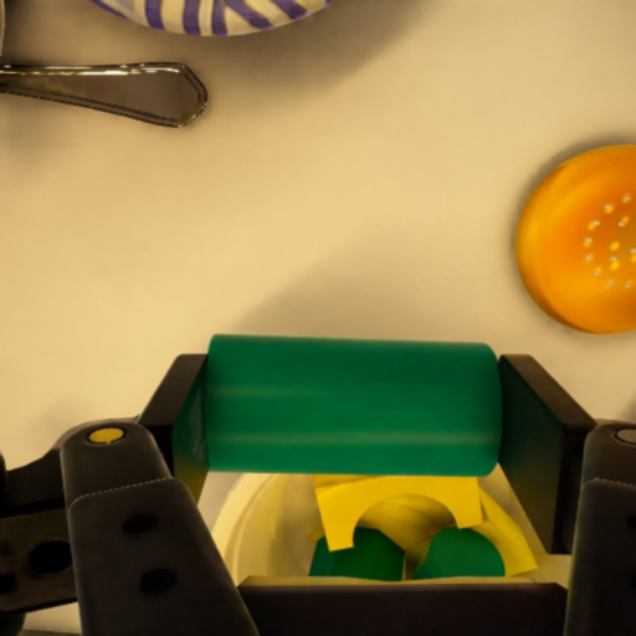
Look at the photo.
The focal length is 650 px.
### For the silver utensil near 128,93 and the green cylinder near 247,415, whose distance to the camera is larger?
the silver utensil

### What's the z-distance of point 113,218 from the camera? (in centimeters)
about 25.1 centimeters

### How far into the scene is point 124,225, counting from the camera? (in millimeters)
about 252 millimeters

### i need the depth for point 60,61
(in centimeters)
about 23.5 centimeters

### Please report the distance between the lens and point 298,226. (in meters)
about 0.254 meters

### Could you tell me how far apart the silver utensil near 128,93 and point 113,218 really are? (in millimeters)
about 46 millimeters

